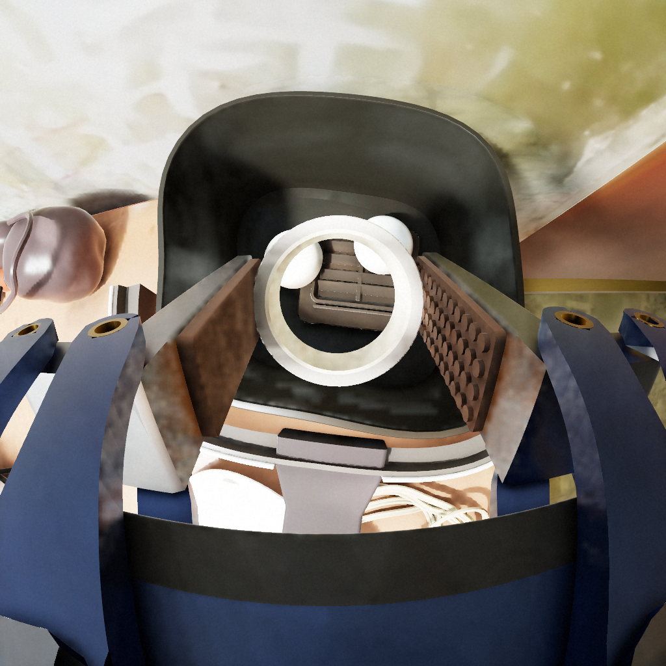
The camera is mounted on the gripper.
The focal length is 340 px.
<question>Need depth of the white ring at 266,284 from the camera. Use a full sentence.</question>
<answer>The range from the camera to the white ring at 266,284 is 86 mm.</answer>
<question>Which lies at the greater depth: point 387,82 or the coiled white cable at 450,512? Use a full sentence.</question>
<answer>Measured from the camera, the farther of point 387,82 and the coiled white cable at 450,512 is the coiled white cable at 450,512.</answer>
<question>Point 208,175 — depth? Tell me briefly.</question>
<answer>Point 208,175 lies at roughly 174 mm from the camera.</answer>
